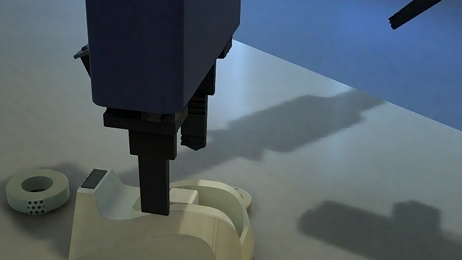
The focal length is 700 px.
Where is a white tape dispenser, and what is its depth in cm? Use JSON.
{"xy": [113, 235], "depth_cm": 44.2}
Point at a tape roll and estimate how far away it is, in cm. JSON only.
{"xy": [54, 196], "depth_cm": 52.0}
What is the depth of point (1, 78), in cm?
75.5
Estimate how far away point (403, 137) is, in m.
0.629
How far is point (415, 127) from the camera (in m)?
0.646
